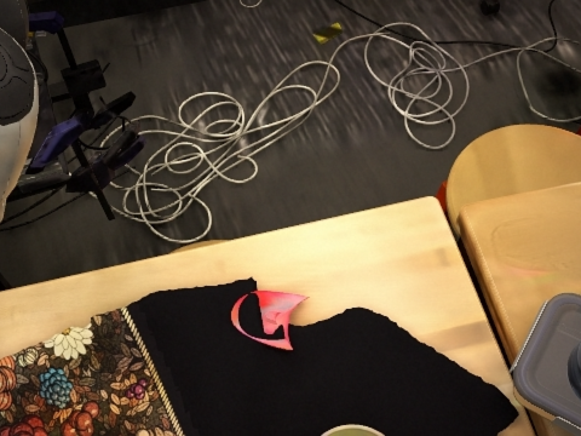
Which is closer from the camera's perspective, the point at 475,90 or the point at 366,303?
the point at 366,303

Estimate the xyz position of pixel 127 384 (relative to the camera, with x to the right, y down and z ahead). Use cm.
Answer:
(-18.8, 19.2, 83.8)

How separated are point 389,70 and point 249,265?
1.524 metres

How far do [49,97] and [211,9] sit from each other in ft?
4.443

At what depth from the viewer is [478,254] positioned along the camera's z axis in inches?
36.76

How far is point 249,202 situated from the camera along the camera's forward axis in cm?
208.6

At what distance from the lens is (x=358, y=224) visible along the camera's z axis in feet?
3.123

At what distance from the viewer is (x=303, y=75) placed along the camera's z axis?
2.306m

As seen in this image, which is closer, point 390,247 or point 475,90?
point 390,247

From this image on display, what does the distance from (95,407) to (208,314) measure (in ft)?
0.547

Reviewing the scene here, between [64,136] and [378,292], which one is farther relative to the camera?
[64,136]

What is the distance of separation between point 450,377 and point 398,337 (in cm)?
7.3

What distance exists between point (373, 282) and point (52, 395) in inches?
15.90

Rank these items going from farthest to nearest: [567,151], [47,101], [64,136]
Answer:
1. [567,151]
2. [47,101]
3. [64,136]

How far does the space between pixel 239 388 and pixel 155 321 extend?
129 millimetres

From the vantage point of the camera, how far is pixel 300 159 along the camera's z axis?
2155 millimetres

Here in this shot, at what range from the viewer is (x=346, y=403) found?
83.3cm

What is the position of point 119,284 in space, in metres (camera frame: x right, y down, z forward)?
(-0.215, 0.083, 0.910)

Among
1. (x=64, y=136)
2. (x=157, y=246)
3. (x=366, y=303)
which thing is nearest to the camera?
(x=366, y=303)

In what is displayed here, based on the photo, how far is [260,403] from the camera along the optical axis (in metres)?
0.825

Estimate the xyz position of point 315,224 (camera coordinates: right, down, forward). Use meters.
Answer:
(0.032, 0.009, 0.952)

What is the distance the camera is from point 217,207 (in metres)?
2.079

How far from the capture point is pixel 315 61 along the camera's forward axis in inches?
91.13
